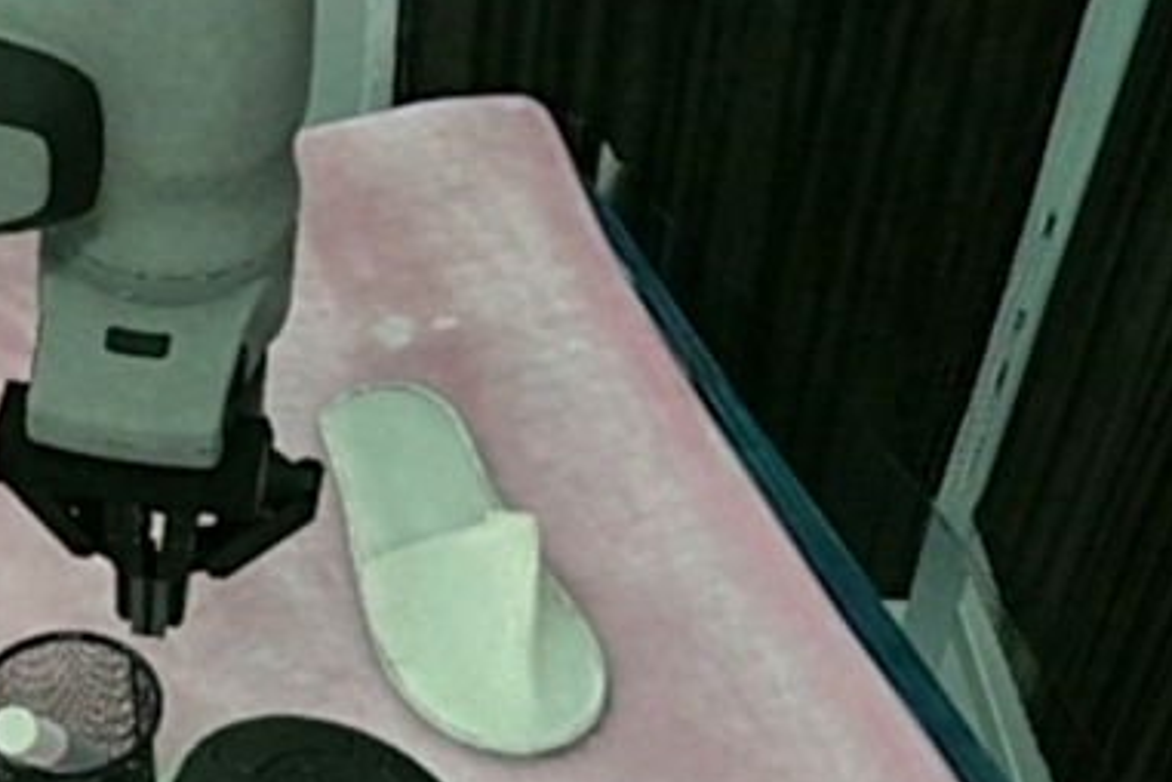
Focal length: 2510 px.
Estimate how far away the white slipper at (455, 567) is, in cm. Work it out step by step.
Real size: about 9.8 cm
Opposite edges: (366, 612), (535, 529)
Apparent size = sqrt((535 - 366)^2 + (612 - 529)^2) = 188 px
Depth = focal length * real size / apparent size = 2510 * 9.8 / 188 = 130.8 cm
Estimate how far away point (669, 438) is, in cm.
140.1
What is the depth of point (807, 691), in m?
1.281
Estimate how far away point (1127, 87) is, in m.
1.700
